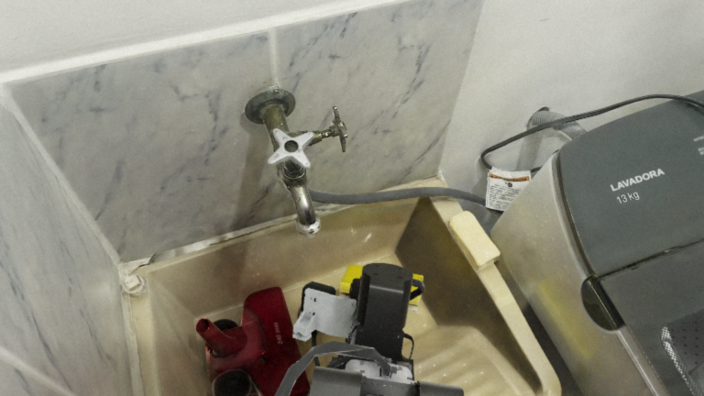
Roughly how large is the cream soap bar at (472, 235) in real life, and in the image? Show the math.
Real size ~ 8.9 cm
Endpoints: (460, 213), (489, 264)
Size in pixels = sqrt((489 - 460)**2 + (264 - 213)**2) = 59 px
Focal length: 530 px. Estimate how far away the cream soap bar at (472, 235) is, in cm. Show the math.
Distance = focal length * real size / size in pixels = 530 * 8.9 / 59 = 79.9 cm
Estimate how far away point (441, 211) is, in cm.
84.1
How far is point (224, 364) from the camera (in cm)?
81.1
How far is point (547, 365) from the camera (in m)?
0.721
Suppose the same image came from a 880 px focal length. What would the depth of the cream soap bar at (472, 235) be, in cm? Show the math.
Distance = focal length * real size / size in pixels = 880 * 8.9 / 59 = 132.7 cm
